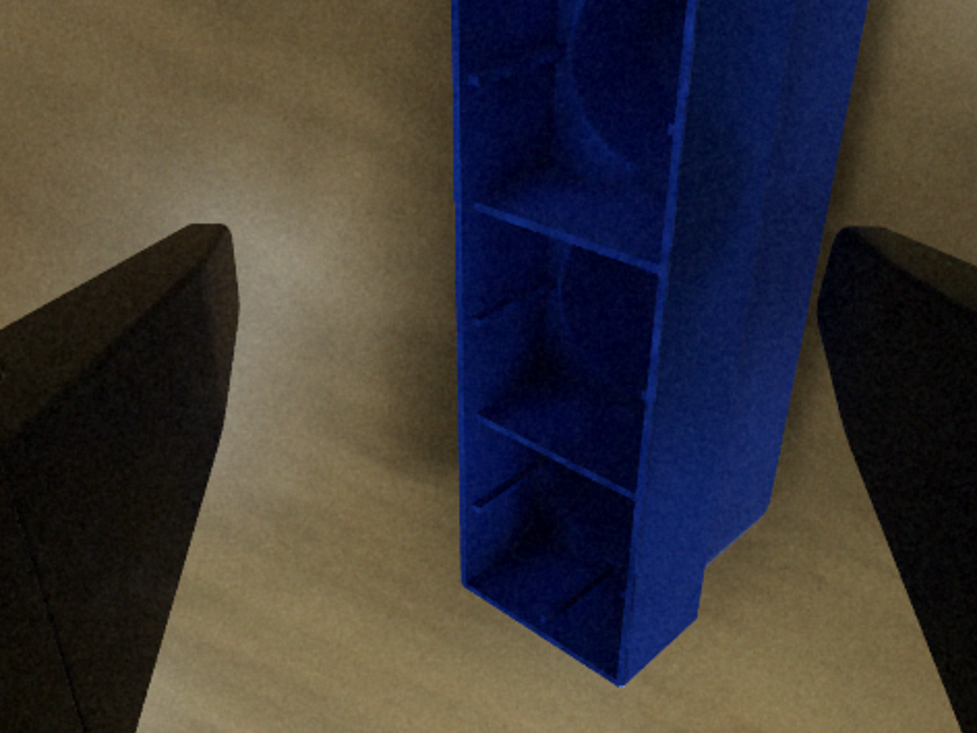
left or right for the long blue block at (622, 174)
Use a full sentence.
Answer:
Aligning the TCP with the long blue block requires a shift to the right.
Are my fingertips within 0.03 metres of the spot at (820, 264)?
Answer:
Nope.
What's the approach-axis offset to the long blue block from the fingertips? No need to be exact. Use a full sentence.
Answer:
In the gripper's forward direction, the gap from the tips to the long blue block measures 0.03 metres.
